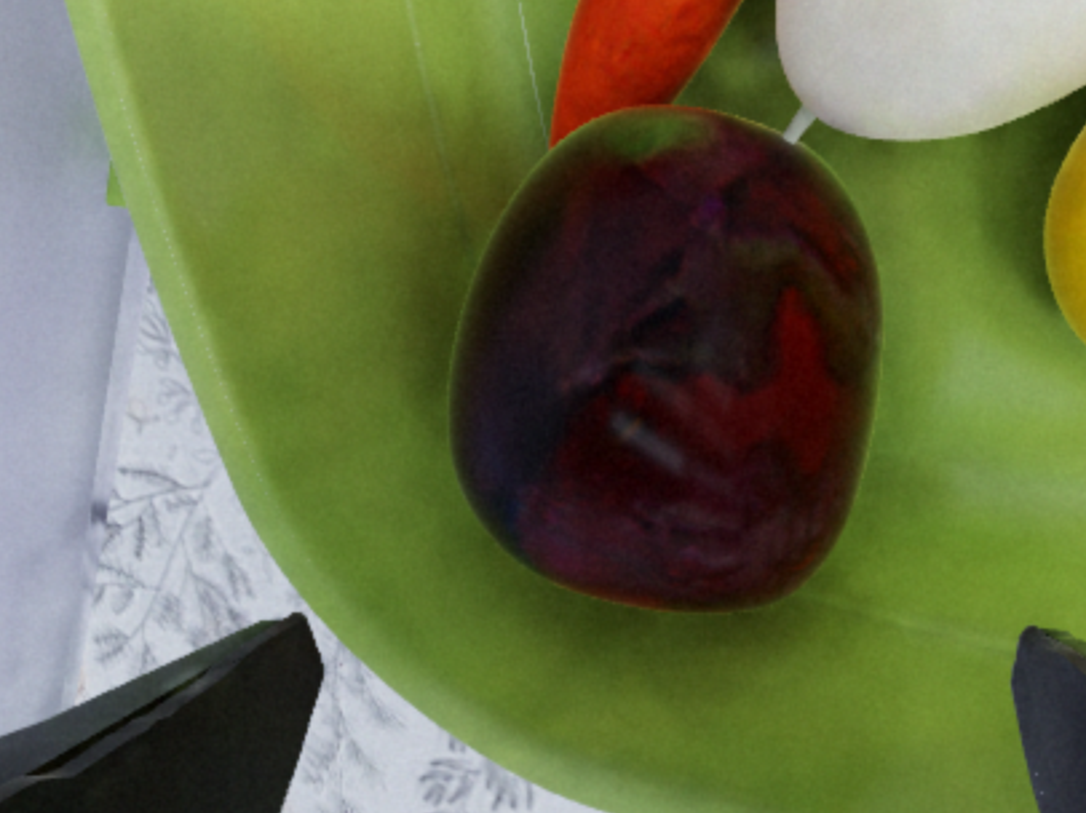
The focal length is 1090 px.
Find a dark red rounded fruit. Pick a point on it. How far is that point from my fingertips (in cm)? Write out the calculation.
Where the fingertips would meet: at (667, 603), depth ≈ 13.0 cm
Dark red rounded fruit: at (739, 316), depth ≈ 16.5 cm
Forward = object depth - fingertip depth = 16.5 - 13.0 = 3.5 cm
Right of the fingertips ≈ 1.0 cm
Down from the fingertips ≈ -3.5 cm
Distance = sqrt(forward^2 + right^2 + down^2) = sqrt(3.5^2 + 1.0^2 + (-3.5)^2) = 5.0 cm
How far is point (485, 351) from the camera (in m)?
0.171
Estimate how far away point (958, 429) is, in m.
0.217
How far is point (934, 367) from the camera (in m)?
0.214
